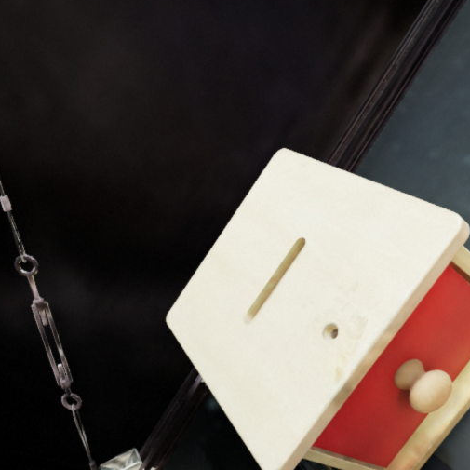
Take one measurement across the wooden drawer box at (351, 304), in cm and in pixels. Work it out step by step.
Actual size ≈ 14.9 cm
Edge pixels: (242, 440), (433, 204)
Size in pixels = √((433 - 242)² + (440 - 204)²) = 304 px
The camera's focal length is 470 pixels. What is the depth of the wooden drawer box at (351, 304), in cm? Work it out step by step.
Distance from the camera = focal length · actual size / size in pixels = 470 · 14.9 / 304 = 23.0 cm
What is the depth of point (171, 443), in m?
0.44
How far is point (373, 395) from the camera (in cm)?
24.3
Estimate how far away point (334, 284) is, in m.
0.24
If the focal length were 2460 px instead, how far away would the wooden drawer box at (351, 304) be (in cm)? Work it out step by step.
Distance from the camera = focal length · actual size / size in pixels = 2460 · 14.9 / 304 = 120.6 cm
